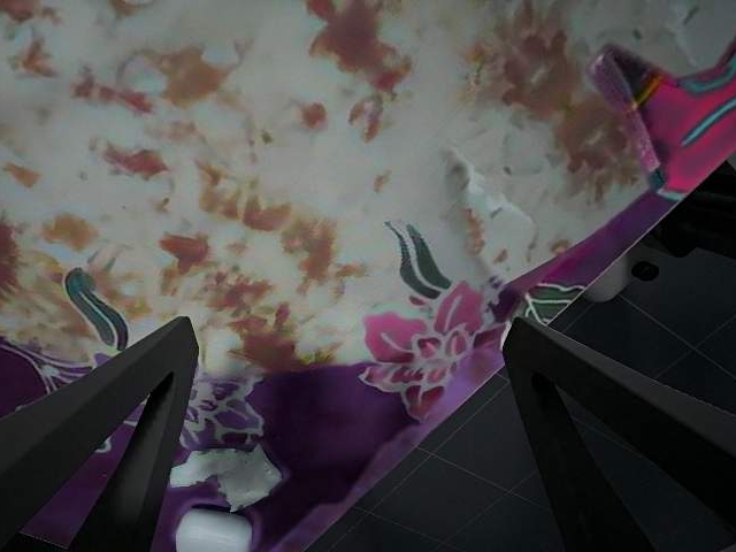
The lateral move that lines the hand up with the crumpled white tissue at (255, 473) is 0.054m to the left.
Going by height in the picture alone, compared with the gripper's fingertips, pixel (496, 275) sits higher.
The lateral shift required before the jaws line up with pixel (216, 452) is 0.080m to the left.
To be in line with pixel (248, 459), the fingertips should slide 0.060m to the left.
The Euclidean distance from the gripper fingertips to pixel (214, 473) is 0.190m.
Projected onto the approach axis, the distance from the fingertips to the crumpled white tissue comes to 0.036m.
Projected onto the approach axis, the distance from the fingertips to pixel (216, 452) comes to 0.045m.
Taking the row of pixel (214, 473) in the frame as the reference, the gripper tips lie above it.
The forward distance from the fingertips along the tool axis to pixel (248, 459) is 0.044m.
